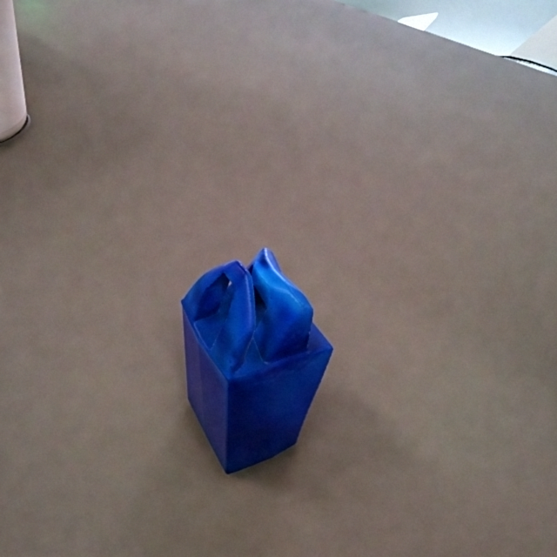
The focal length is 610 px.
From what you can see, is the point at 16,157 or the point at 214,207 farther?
the point at 16,157

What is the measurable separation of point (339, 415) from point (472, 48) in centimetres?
49.6

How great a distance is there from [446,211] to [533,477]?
201 millimetres

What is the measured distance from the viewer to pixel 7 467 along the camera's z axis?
10.58 inches

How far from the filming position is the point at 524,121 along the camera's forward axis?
52.7 cm

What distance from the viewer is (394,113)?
0.528 metres

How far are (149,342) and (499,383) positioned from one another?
184 mm

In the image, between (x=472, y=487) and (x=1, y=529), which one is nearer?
(x=1, y=529)

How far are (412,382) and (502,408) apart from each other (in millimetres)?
45

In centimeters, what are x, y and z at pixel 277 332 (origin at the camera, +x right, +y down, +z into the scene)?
(-0.1, 2.1, 23.3)

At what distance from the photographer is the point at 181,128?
494 mm

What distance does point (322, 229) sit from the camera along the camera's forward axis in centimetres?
40.4

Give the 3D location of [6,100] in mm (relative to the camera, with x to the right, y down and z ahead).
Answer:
(-199, -130, 446)

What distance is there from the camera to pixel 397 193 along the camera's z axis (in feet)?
1.438

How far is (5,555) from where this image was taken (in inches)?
9.49

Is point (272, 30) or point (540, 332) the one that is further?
point (272, 30)

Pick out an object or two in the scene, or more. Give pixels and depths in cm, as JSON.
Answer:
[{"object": "blue container", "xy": [277, 372], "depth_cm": 23.8}]

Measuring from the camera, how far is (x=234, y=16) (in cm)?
68.1
